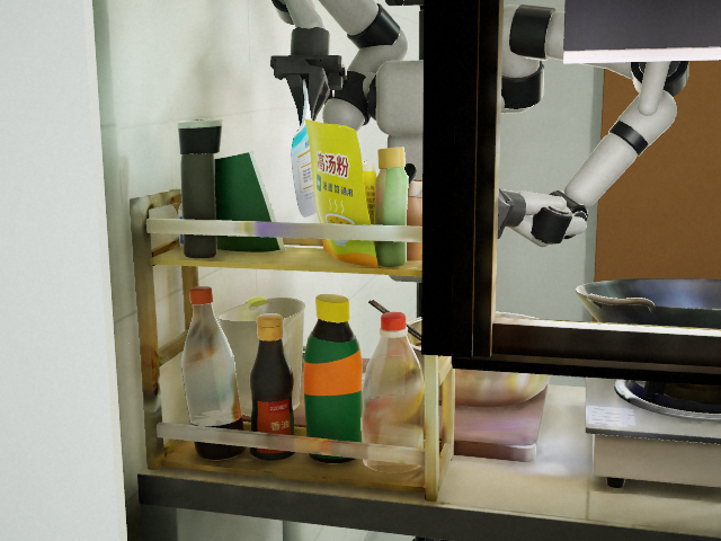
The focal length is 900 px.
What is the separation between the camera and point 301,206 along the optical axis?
131.4 cm

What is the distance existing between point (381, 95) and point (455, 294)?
2.370ft

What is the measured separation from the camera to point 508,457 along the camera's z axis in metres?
1.273

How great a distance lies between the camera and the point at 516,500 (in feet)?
3.792

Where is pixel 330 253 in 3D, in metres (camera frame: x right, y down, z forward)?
(-0.040, -0.023, 1.213)

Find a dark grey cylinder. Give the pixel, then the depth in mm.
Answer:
(201, 209), 1181 mm

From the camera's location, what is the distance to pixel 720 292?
53.94 inches

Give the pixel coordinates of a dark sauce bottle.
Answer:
(275,417)

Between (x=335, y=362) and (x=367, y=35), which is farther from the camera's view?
(x=367, y=35)

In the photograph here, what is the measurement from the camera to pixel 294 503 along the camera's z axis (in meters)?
1.192

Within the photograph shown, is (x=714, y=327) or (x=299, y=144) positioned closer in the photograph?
(x=714, y=327)

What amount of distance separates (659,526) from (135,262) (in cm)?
73.6

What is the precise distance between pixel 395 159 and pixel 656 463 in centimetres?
50.8

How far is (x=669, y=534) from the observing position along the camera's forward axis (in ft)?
3.521

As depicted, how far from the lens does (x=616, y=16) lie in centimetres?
103.0

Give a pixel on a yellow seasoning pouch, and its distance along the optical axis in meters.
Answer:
(346,167), 1.117 meters

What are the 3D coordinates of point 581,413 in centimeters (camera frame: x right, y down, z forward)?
(35.7, 23.0, 146.0)

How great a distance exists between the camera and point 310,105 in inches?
50.03

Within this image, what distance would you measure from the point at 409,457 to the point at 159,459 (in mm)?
357

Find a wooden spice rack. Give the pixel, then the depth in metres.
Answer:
[143,267], 1.190 metres

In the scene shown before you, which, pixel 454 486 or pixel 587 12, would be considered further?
pixel 454 486
